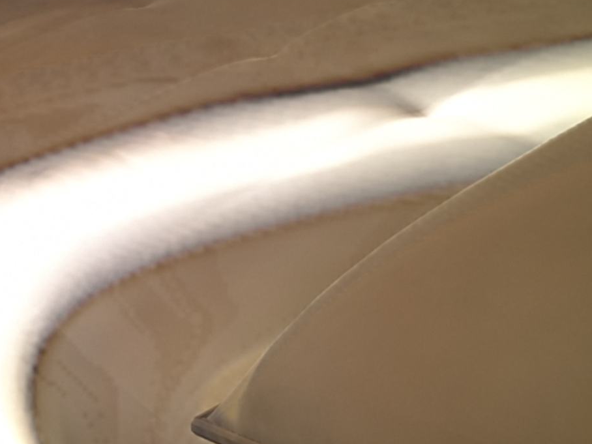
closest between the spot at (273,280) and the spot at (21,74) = The spot at (273,280).
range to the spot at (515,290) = 429 mm.
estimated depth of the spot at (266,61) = 954 mm.
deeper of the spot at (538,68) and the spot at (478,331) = The spot at (538,68).
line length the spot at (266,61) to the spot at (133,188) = 211 mm.
